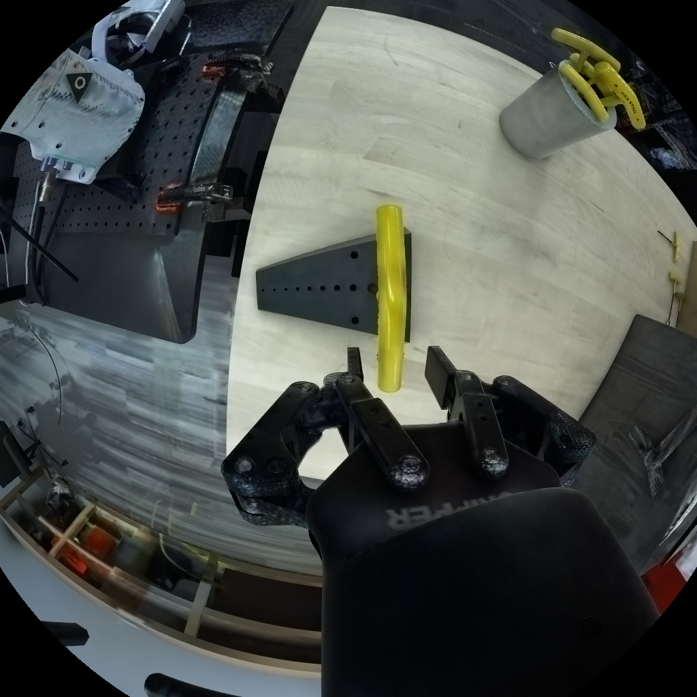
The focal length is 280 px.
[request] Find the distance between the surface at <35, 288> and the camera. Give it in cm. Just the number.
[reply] 27.3
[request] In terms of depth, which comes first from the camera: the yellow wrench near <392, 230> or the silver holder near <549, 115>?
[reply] yellow wrench
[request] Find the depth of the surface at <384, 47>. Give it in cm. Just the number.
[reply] 25.2
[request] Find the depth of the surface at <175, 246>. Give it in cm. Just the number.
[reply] 30.6
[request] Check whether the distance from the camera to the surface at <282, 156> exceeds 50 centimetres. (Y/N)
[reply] N
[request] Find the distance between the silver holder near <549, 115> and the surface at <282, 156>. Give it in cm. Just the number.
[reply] 34.8
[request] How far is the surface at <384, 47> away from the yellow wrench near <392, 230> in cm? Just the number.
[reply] 39.3
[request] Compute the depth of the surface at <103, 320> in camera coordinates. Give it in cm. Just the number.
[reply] 32.6
